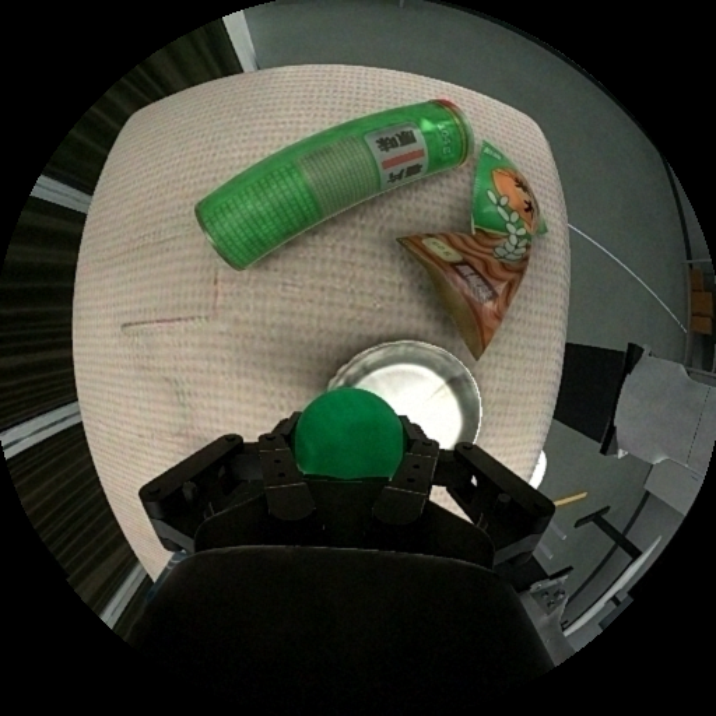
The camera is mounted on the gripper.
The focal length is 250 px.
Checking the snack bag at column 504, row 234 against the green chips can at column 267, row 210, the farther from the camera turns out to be the snack bag.
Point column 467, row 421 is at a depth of 21 cm.
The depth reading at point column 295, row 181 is 12 cm.
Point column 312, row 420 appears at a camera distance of 12 cm.
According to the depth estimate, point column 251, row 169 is 12 cm from the camera.
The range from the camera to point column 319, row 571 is 2 cm.
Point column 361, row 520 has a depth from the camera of 6 cm.
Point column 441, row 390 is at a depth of 21 cm.
